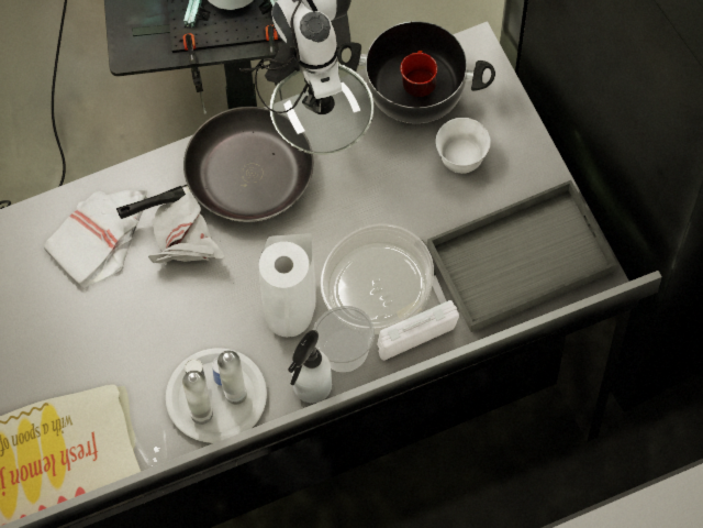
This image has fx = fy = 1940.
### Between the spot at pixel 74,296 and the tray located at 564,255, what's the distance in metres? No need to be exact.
Approx. 1.2 metres.

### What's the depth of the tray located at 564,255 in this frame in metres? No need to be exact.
Approx. 4.6 metres.

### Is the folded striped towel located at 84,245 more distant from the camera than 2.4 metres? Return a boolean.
True

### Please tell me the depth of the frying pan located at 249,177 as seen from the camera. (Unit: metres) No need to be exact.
Approx. 4.7 metres.

